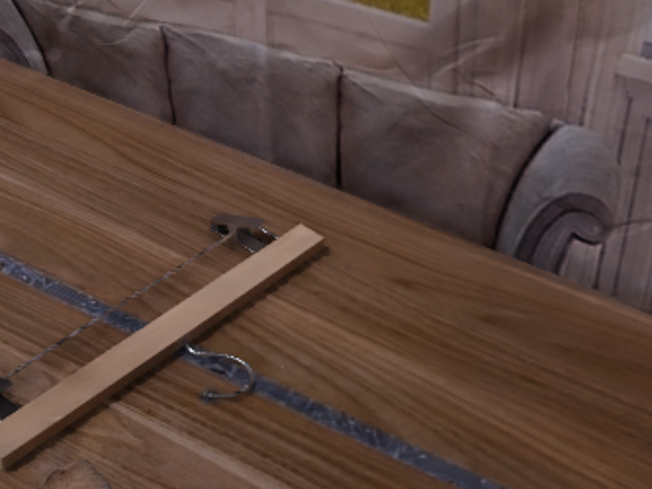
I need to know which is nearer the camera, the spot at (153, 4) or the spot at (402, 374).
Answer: the spot at (402, 374)
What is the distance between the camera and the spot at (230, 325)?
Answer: around 962 mm
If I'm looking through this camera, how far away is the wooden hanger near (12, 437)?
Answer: around 828 mm
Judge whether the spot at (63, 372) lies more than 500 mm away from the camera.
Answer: yes
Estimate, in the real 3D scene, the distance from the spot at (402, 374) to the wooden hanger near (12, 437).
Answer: around 296 mm
